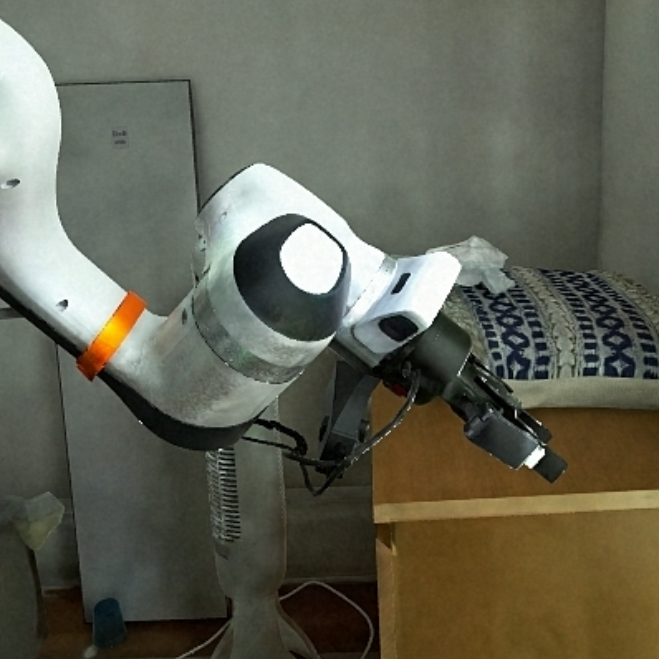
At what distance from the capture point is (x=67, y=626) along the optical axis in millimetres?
1927

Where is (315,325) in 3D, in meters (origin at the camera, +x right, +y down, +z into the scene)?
(-0.008, -0.004, 0.492)

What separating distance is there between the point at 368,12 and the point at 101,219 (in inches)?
28.40

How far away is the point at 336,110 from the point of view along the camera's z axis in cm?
159.0

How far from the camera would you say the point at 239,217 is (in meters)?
0.536

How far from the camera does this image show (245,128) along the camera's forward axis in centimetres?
162.1

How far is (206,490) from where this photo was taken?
181.8 centimetres

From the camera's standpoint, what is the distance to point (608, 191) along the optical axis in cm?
153.9

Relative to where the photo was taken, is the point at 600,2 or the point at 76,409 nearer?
the point at 600,2

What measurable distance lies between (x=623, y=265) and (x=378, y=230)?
53.0 centimetres

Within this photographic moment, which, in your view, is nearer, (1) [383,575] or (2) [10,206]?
(2) [10,206]

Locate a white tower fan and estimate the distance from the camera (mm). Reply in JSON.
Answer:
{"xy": [250, 649], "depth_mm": 1567}

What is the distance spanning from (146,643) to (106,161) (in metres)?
1.086

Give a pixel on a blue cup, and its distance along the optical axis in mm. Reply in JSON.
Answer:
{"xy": [105, 610], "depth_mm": 1839}

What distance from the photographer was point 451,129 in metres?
1.585

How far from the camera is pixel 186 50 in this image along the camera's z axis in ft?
5.159

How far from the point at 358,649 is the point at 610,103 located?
131.1 cm

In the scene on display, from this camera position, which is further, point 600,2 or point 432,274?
point 600,2

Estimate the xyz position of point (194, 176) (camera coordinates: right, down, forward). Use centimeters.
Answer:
(-28.7, -33.1, 164.0)
